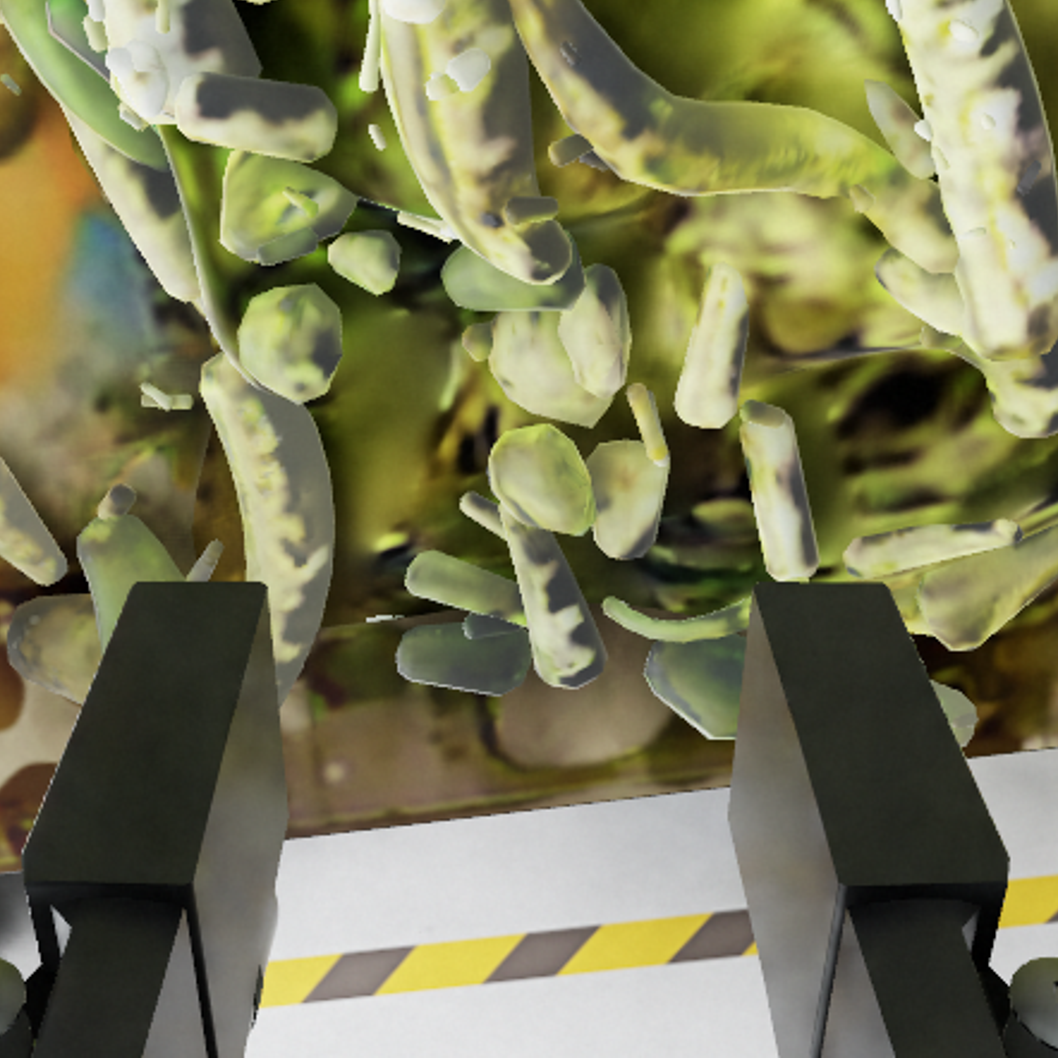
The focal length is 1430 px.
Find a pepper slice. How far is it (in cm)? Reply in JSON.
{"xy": [49, 659], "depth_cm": 25.8}
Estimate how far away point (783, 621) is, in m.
0.075
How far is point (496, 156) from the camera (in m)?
0.186
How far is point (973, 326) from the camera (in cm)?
20.4
